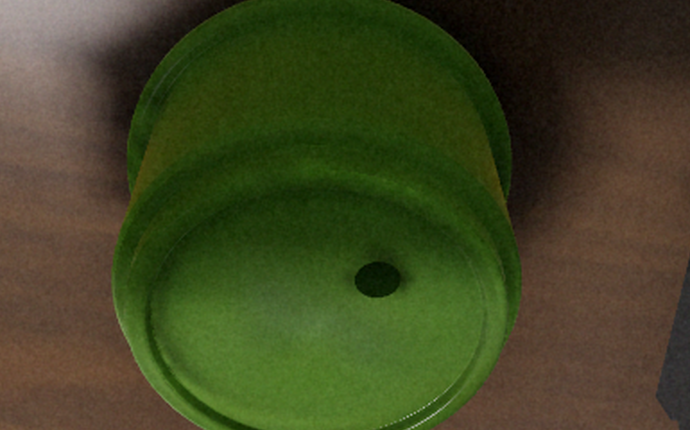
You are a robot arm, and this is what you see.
Quick one: depth of the green cup located at (382, 242)?
A. 0.194 meters
B. 0.064 meters
C. 0.112 meters
=> B
Quick one: depth of point (352, 9)?
A. 0.169 meters
B. 0.080 meters
=> B
Quick one: depth of point (551, 187)?
A. 0.097 meters
B. 0.037 meters
C. 0.023 meters
D. 0.060 meters
=> A
Quick one: depth of point (434, 296)?
A. 0.038 meters
B. 0.022 meters
C. 0.012 meters
D. 0.068 meters
=> D
Quick one: depth of point (411, 402)?
A. 0.784 meters
B. 0.360 meters
C. 0.076 meters
D. 0.165 meters
=> C
Quick one: depth of point (239, 232)?
A. 0.064 meters
B. 0.112 meters
=> A
Camera-to-point (99, 51) range?
A. 0.086 meters
B. 0.052 meters
=> A
